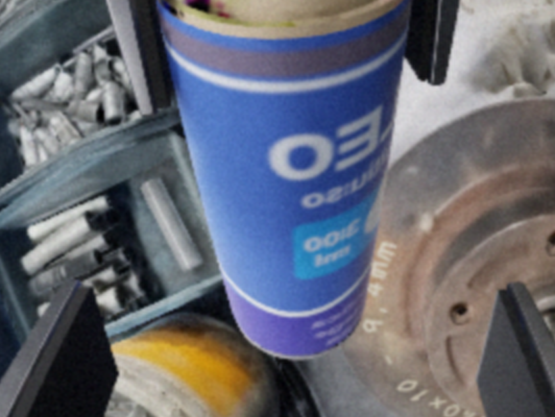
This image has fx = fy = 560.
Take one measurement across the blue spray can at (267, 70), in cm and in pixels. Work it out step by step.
True size ≈ 5.2 cm
Edge pixels: (167, 56), (400, 89)
Apparent size = √((400 − 167)² + (89 − 56)²) = 235 px
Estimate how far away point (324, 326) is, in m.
0.193
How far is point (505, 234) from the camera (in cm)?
28.3
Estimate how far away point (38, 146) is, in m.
0.483
